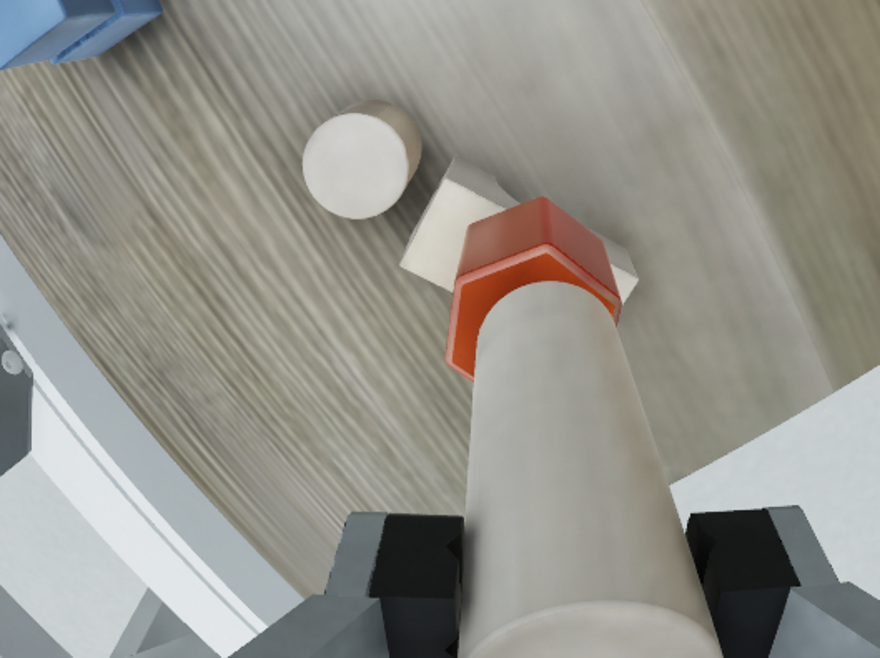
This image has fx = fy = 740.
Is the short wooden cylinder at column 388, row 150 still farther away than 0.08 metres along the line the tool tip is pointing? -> Yes
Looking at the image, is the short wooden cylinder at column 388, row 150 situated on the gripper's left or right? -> left
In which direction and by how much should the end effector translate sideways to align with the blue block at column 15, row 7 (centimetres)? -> 13.3 to the left
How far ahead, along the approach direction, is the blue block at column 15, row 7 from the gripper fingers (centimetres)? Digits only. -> 8.6
